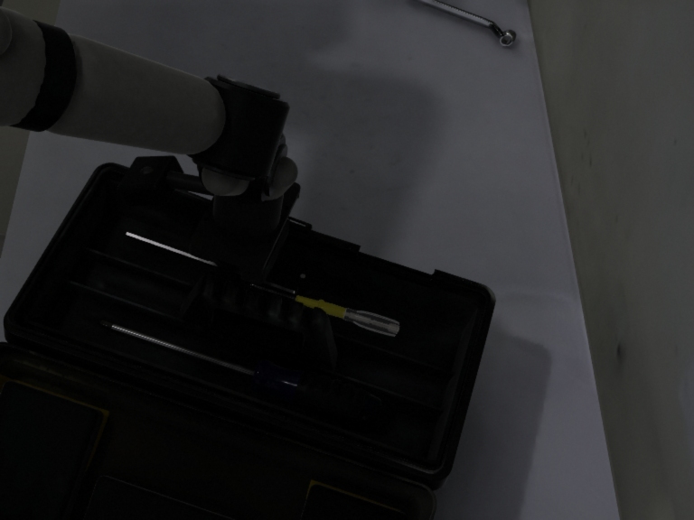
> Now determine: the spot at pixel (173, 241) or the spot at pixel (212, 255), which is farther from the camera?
the spot at pixel (173, 241)
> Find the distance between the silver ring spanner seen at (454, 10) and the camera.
1392 mm
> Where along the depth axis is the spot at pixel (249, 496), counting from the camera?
889 mm
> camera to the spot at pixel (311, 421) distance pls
876 mm
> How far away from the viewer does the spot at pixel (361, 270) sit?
986 mm
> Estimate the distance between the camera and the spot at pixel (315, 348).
929 mm
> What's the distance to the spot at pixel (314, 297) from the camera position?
1002 mm
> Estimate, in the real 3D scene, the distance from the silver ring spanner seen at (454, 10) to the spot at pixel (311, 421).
709 mm
